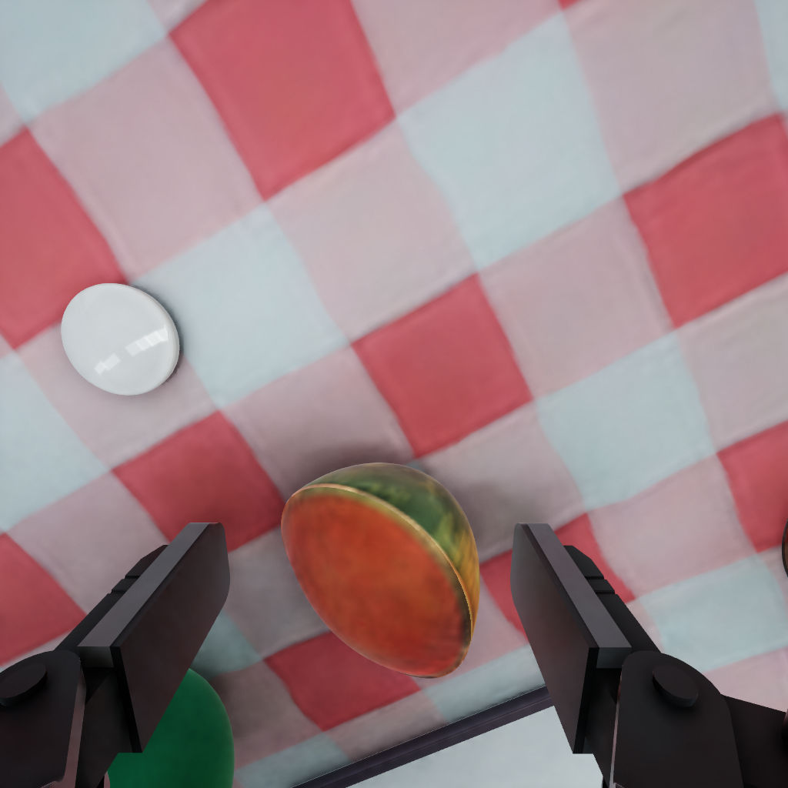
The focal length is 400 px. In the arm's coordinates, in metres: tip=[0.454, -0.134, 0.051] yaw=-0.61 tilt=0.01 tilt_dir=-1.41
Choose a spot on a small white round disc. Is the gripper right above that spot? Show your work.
Small white round disc: pixel (121, 346)
Spot straight below the gripper: (373, 506)
Gap right in the picture ≈ -0.062 m
Gap up in the picture ≈ 0.051 m
Picture right, in the arm's axes = (cos(yaw), sin(yaw)) = (cos(-0.61), sin(-0.61)) = (0.820, -0.573)
Picture up, in the arm's axes = (-sin(yaw), cos(yaw)) = (0.573, 0.820)
Move = gap right * picture right + gap up * picture up = -0.062 * (0.820, -0.573) + 0.051 * (0.573, 0.820) = (-0.022, 0.077) m
Target = tip + move = (0.454, -0.134) + (-0.022, 0.077) = (0.432, -0.057) m
Distance to move = sqrt((-0.022)^2 + 0.077^2) = 0.080 m
Lined up (within 0.02 m)? 0.080 >= 0.02, so no
